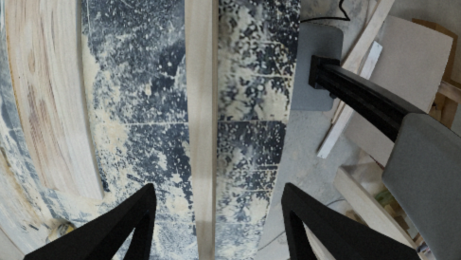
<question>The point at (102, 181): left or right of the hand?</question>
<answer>Left.</answer>
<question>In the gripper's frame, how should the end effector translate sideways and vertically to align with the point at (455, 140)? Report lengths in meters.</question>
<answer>Right by 0.394 m; down by 0.023 m.</answer>
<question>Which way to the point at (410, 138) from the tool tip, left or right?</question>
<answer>Right.</answer>
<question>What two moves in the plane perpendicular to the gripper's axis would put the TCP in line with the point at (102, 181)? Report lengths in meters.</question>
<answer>Left by 0.243 m; down by 0.213 m.</answer>
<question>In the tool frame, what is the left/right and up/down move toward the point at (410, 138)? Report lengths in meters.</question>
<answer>Right by 0.359 m; down by 0.062 m.</answer>
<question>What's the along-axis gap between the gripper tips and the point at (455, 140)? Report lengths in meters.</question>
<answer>0.086 m.</answer>
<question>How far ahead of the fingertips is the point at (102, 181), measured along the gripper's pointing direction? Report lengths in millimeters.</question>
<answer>243 mm.</answer>
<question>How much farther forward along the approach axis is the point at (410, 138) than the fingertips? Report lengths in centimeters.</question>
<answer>16.6 cm.</answer>
